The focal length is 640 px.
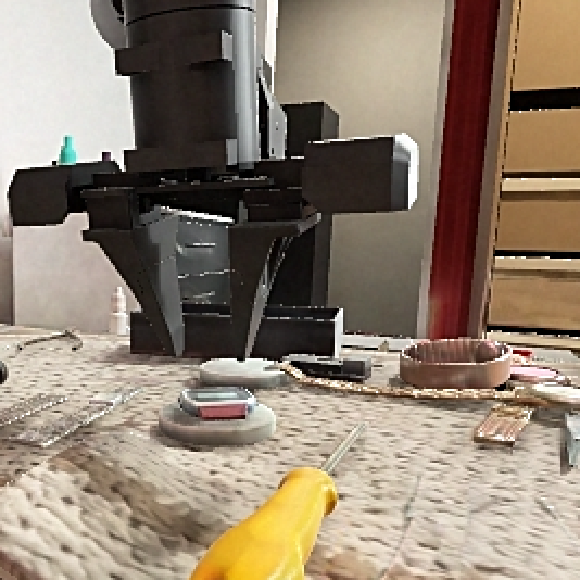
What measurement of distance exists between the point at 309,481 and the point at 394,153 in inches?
4.94

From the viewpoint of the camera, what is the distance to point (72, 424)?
0.972ft

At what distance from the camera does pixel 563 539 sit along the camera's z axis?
224 millimetres

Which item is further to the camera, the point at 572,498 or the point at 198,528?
the point at 572,498

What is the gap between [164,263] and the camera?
318 millimetres

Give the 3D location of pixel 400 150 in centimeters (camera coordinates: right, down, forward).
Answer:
(3.7, -5.0, 26.3)

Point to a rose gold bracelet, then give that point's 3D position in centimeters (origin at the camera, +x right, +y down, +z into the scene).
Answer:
[494, 355], at (11.4, 4.1, 42.3)

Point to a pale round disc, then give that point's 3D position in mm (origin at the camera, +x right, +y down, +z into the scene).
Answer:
(261,420), at (-15, 62, 302)

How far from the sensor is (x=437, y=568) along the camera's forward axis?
197 millimetres

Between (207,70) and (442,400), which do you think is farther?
(442,400)

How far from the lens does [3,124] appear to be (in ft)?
6.10

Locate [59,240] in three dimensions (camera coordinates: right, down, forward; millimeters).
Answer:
(-652, -140, 1727)

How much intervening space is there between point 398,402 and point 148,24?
239 millimetres

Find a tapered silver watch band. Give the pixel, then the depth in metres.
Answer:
(31, 402), 0.330 metres

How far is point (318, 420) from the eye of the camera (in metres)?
0.34

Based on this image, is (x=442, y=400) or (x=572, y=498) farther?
(x=442, y=400)

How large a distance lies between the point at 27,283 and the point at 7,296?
20.7cm

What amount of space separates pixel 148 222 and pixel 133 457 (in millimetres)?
124

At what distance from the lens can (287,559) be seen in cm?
15.8

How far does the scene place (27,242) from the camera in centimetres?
174.5
